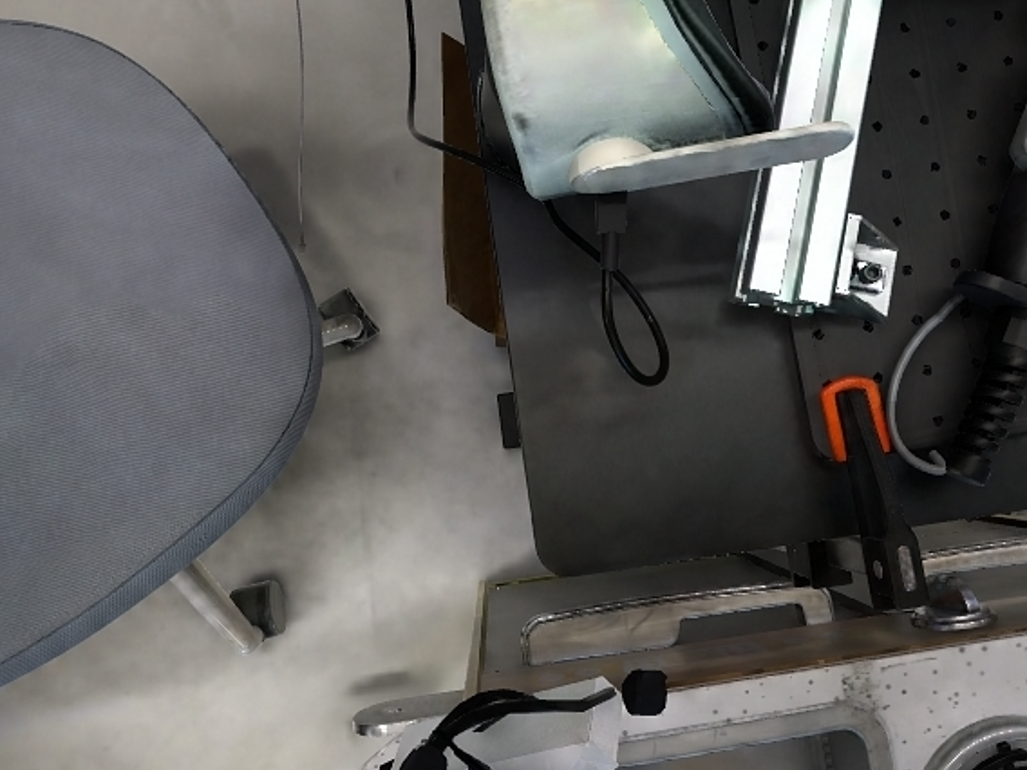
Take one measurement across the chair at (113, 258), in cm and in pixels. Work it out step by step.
Actual size ≈ 44.2 cm
Edge pixels: (113, 47), (113, 621)
Apparent size = 621 - 47 = 574 px
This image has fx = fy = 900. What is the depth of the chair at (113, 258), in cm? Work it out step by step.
Distance = focal length * actual size / apparent size = 900 * 44.2 / 574 = 69.3 cm
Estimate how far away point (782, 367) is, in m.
0.453
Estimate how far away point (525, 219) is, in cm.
45.8
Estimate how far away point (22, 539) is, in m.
0.658
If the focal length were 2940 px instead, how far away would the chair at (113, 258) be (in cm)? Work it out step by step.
Distance = focal length * actual size / apparent size = 2940 * 44.2 / 574 = 226.4 cm
